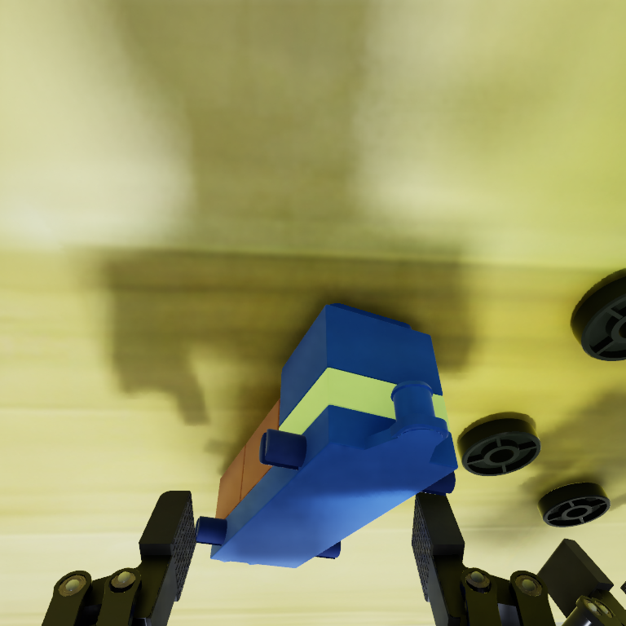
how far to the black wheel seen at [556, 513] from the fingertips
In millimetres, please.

approx 128 millimetres

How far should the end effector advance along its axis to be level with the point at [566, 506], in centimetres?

Looks like 6 centimetres.

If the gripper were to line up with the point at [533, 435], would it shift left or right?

Right, I think.

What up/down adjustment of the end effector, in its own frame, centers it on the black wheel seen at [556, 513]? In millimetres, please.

Move the gripper 48 millimetres down.

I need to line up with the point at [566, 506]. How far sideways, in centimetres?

11 centimetres right.

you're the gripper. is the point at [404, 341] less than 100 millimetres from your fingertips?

Yes.

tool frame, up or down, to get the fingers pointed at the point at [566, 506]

You'd move down.

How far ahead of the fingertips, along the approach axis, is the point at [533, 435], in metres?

0.03 metres or so.

